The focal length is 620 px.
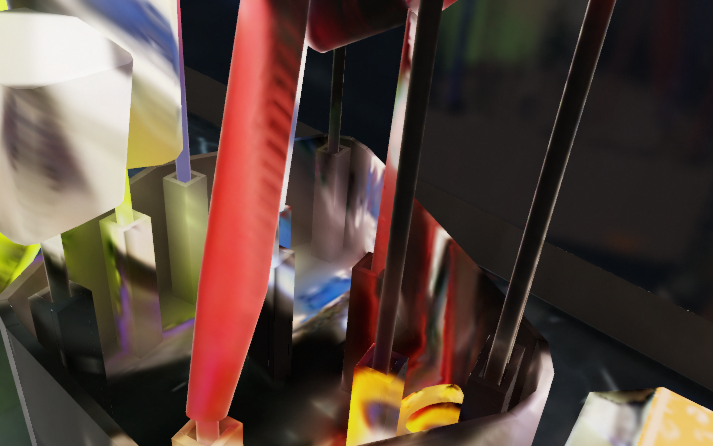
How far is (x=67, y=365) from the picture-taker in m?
0.171

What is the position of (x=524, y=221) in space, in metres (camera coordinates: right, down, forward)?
(0.069, -0.001, 0.245)

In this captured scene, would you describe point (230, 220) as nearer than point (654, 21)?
Yes

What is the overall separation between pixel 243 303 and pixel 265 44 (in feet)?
0.158

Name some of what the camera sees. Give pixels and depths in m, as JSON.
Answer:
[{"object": "white block", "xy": [32, 186], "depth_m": 0.129}]

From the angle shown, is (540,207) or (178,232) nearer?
(540,207)

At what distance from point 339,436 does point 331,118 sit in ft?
0.367

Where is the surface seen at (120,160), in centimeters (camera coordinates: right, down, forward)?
(-5.1, -1.4, 14.4)

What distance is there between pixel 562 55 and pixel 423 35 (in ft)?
0.400

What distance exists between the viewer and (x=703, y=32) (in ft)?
0.569

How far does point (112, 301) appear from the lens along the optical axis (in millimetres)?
211

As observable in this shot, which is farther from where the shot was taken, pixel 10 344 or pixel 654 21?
pixel 654 21

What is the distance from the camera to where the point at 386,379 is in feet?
0.487

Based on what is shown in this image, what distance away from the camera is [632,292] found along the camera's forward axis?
224 millimetres

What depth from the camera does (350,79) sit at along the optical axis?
281 mm

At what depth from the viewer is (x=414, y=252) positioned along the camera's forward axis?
221mm

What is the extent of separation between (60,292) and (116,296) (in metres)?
0.045

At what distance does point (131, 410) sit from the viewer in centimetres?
20.2
